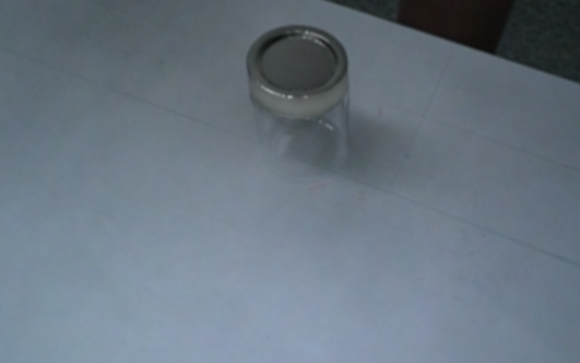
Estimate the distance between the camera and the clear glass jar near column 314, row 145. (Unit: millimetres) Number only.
387
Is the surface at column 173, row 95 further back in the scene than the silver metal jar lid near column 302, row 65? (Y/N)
Y.
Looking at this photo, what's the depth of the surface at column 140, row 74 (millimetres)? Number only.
513
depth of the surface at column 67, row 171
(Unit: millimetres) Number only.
458
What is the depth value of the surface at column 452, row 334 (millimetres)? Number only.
353
